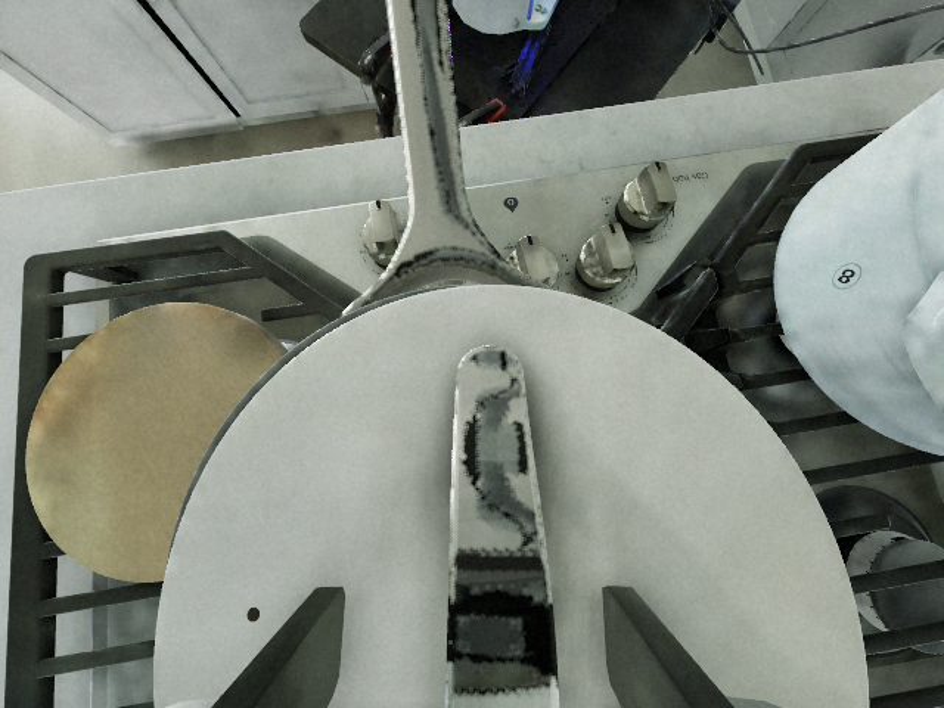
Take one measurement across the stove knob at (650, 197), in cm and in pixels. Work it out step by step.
Real size ≈ 4.1 cm
Edge pixels: (633, 180), (668, 215)
Apparent size = √((668 − 633)² + (215 − 180)²) = 49 px
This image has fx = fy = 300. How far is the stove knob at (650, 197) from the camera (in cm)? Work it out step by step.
Distance from the camera = focal length × real size ÷ apparent size = 300 × 4.1 ÷ 49 = 25.1 cm
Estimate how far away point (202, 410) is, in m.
0.200
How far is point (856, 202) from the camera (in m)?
0.168
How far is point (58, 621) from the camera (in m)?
0.238
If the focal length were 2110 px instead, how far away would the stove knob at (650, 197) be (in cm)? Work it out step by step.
Distance from the camera = focal length × real size ÷ apparent size = 2110 × 4.1 ÷ 49 = 176.6 cm
